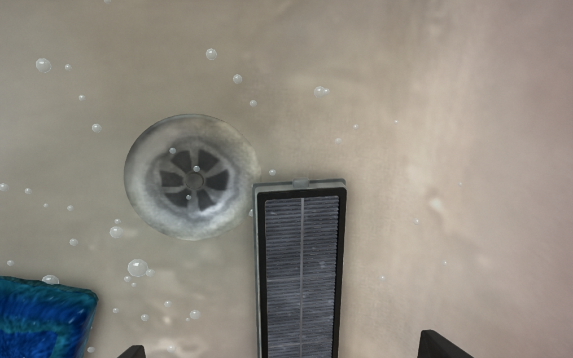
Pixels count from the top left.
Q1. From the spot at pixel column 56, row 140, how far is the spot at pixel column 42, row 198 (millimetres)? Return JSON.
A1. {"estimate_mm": 31}

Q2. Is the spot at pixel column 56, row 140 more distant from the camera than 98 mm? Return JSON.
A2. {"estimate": true}

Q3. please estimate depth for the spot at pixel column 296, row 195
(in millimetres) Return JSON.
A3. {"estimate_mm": 206}

